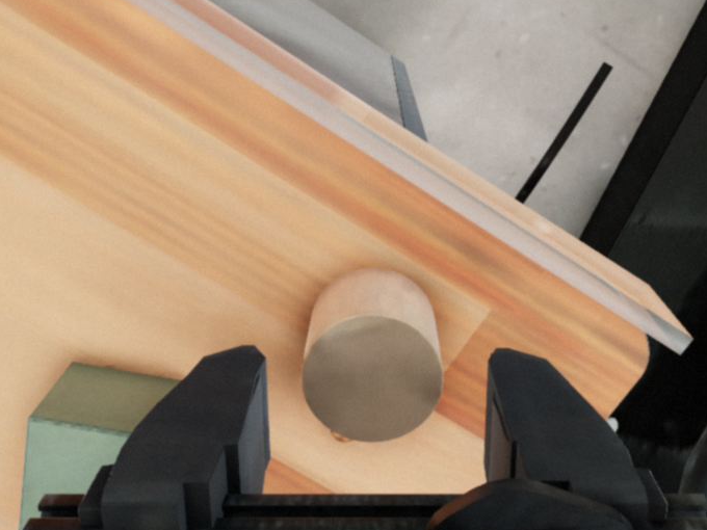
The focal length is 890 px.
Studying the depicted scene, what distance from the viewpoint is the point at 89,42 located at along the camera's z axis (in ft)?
0.623

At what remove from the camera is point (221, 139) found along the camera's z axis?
0.642ft

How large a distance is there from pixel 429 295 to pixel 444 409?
0.098 ft

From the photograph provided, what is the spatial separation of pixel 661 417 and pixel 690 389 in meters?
0.028

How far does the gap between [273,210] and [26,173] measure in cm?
5.5

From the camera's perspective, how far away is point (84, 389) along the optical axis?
7.91 inches

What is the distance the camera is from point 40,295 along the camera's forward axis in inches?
8.19

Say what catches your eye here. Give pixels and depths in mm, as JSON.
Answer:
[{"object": "natural wood cylinder", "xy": [374, 394], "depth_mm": 181}]

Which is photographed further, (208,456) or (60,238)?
(60,238)

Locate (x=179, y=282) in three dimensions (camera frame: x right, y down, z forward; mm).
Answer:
(-40, 4, 206)

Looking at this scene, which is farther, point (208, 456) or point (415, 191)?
point (415, 191)

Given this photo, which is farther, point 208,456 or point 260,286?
point 260,286

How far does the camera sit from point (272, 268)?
0.671 feet

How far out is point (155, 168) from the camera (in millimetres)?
198

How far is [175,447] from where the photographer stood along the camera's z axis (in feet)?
0.438

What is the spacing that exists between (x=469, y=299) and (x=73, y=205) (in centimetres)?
9.2

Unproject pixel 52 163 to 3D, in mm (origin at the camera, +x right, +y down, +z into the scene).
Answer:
(-66, -22, 198)

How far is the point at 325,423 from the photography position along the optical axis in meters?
0.184
